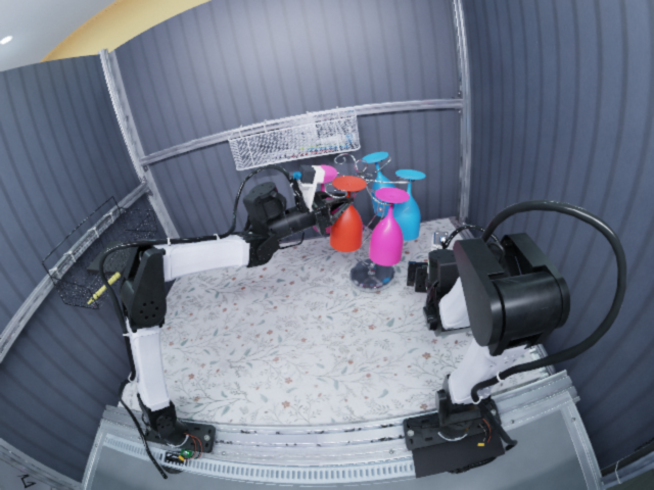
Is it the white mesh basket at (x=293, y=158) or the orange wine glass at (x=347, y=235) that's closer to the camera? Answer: the orange wine glass
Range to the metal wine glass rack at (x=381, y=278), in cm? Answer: about 82.4 centimetres
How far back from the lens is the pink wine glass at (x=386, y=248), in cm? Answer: about 63.9 centimetres
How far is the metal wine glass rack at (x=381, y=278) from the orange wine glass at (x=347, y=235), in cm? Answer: about 22.9 centimetres
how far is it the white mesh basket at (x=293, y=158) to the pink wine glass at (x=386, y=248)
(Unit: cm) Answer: about 40.2 centimetres
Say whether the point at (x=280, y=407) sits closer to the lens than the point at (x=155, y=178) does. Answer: yep
